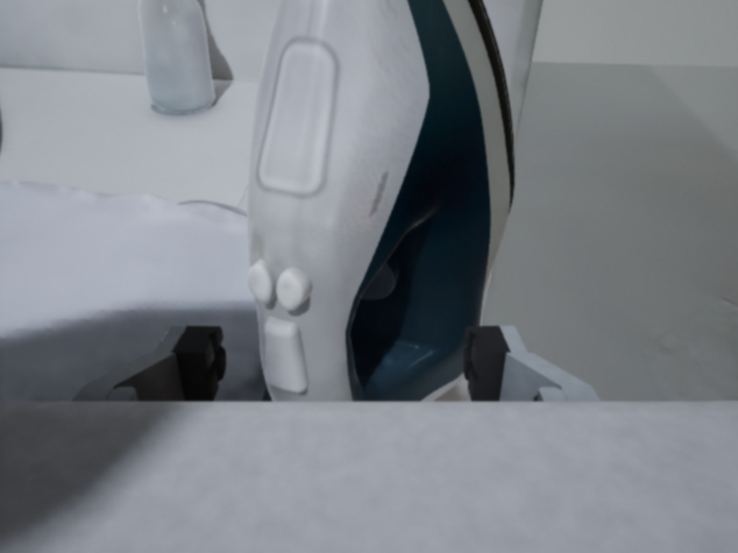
Prompt: What's the z-distance of the spray bottle at pixel (x=172, y=54) from the camera in m? Roughly is fine. Reply in plain English.
Response: Maybe 0.53 m.

Prompt: At what distance from the camera does the surface at (x=350, y=229) appear in m? Roughly is fine. Reply in plain English.
Response: That's 0.15 m.

Prompt: Measure the surface at (x=286, y=78) to the spray bottle at pixel (x=172, y=54), straight line. Use m. Roughly is fine. Reply in plain English.
Response: ~0.47 m

Prompt: the camera and the surface at (x=296, y=266) less than 0.1 m apart?
Response: nope

Prompt: At what distance from the camera does the surface at (x=144, y=51) appear in m? Roughly is fine. Reply in plain English.
Response: Roughly 0.55 m.

Prompt: farther from camera: the surface at (x=5, y=217) than the surface at (x=310, y=262)?
Response: yep

Prompt: Is the surface at (x=488, y=211) further back in the scene than the surface at (x=286, y=78)?
Response: yep

